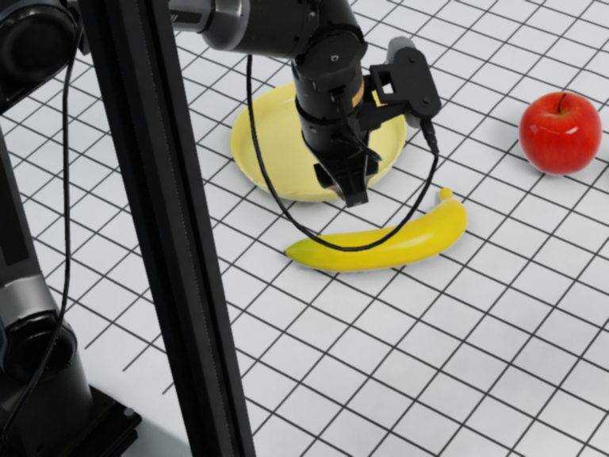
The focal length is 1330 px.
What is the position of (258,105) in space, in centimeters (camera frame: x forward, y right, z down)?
(143.6, -4.9, -13.2)

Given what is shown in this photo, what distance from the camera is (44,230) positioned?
4.434ft

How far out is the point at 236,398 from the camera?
0.84 metres

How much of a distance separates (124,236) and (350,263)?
241mm

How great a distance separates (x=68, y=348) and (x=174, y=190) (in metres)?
0.40

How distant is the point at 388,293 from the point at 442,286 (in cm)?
5.0

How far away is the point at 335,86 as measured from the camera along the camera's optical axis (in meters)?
1.07

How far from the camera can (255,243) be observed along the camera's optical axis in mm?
1311

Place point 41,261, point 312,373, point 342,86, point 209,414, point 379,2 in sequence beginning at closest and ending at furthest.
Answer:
point 209,414 < point 342,86 < point 312,373 < point 41,261 < point 379,2

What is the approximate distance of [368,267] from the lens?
125.1 cm

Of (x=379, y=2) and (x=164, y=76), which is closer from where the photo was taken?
(x=164, y=76)

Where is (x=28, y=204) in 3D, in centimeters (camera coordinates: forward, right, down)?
(138.1, -28.6, -2.5)

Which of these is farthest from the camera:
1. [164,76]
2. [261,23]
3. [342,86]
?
[342,86]

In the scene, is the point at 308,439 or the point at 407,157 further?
the point at 407,157

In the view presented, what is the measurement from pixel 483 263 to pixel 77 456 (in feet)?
1.37

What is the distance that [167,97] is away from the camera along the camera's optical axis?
2.193ft

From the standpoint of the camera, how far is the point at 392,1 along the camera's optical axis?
157.6cm

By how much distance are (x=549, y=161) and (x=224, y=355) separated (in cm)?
58.8

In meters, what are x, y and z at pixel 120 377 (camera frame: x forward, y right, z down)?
(1.207, -0.167, 0.135)

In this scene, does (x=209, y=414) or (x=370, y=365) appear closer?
(x=209, y=414)

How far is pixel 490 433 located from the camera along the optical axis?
1.13 meters

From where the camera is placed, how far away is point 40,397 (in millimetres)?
1098

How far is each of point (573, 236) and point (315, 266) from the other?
0.25 meters
